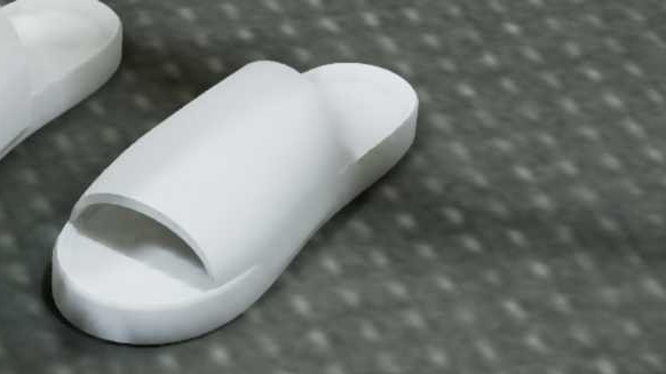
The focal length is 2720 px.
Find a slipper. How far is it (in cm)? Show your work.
Position in the image: (142, 267)
Edges: (161, 123), (293, 258)
Size in pixels = sqrt((293 - 161)^2 + (258 - 123)^2) = 189 px
Actual size: about 9.4 cm
Distance = focal length * actual size / size in pixels = 2720 * 9.4 / 189 = 135.3 cm
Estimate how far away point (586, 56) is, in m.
1.555
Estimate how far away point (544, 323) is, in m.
1.347
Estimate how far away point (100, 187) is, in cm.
133.4
